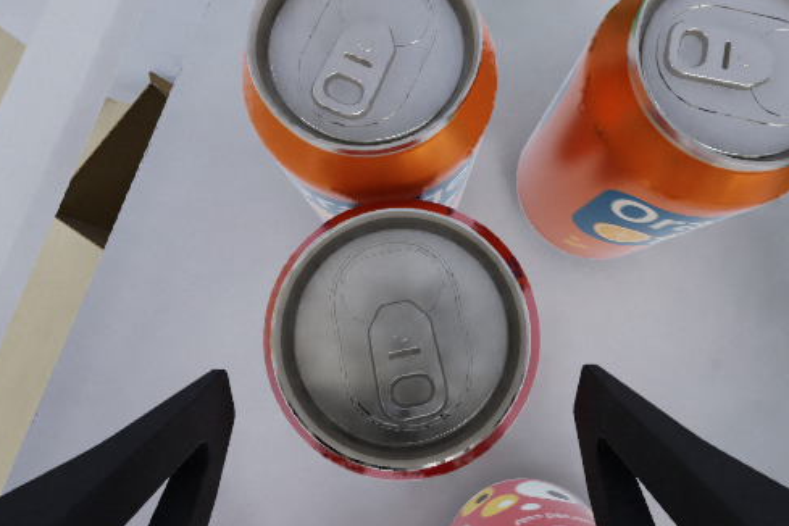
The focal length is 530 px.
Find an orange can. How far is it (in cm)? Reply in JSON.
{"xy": [371, 63], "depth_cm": 12.2}
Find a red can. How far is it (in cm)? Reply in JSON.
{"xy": [426, 300], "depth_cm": 11.4}
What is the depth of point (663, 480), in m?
0.08
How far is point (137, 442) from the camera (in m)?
0.08
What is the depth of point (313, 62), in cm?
12.3
